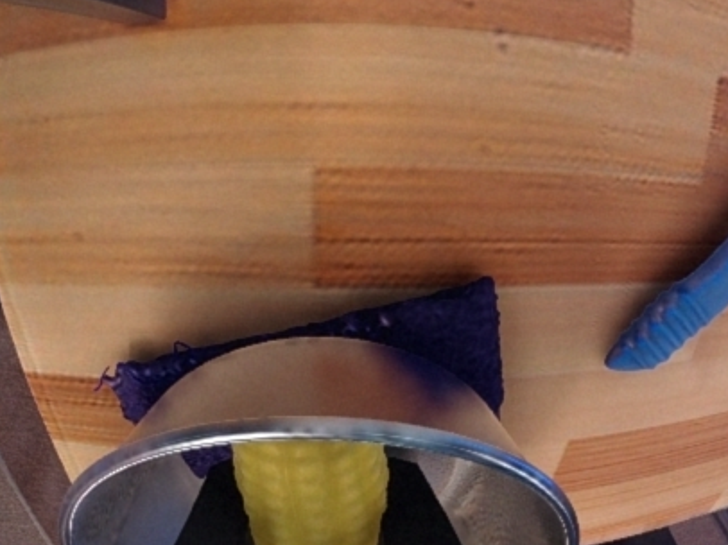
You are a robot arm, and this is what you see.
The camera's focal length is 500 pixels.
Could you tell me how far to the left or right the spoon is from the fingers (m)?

right 0.102

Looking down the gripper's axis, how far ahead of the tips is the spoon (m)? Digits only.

0.007

